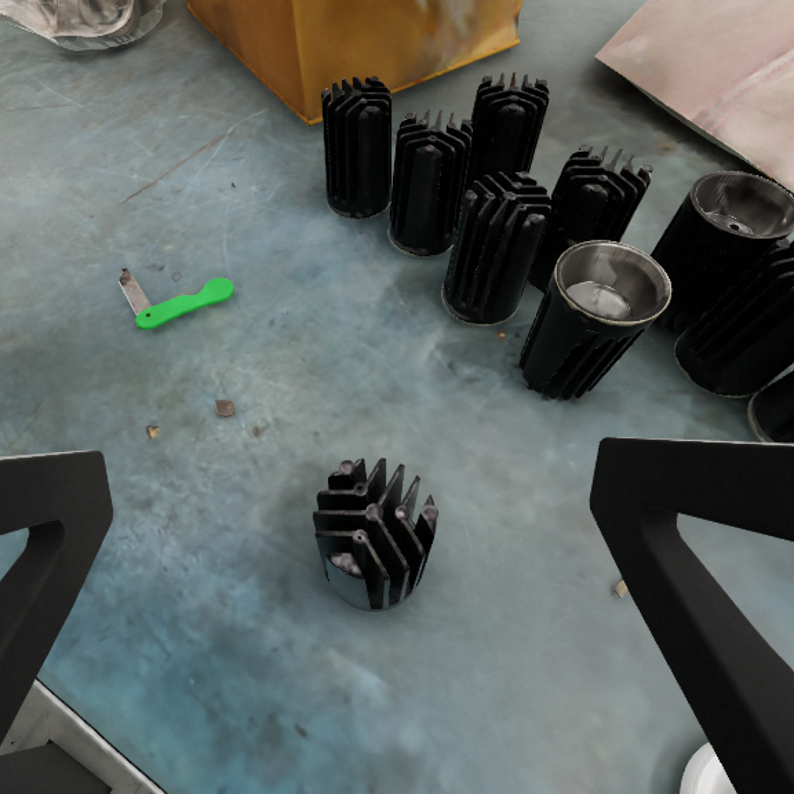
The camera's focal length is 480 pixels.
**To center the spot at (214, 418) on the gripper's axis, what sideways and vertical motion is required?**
Aligning the claw with the spot at (214, 418) in the gripper's own frame takes 0.077 m to the left and 0.055 m down.

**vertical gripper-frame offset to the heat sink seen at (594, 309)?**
You need 0.010 m up.

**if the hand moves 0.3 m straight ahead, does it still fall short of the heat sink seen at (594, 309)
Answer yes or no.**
No.

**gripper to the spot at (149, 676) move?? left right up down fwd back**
It's 0.088 m to the left, 0.141 m down and 0.083 m forward.

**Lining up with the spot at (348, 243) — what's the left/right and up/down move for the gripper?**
0.001 m to the left and 0.040 m up in the tool frame.

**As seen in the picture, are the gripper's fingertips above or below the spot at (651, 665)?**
In the picture, the gripper's fingertips are above the spot at (651, 665).

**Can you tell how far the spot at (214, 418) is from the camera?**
The spot at (214, 418) sits about 0.273 m away.

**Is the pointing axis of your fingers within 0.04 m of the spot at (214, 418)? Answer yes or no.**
No.

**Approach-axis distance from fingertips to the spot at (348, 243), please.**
Still 0.276 m.

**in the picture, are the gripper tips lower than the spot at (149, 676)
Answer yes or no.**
No.

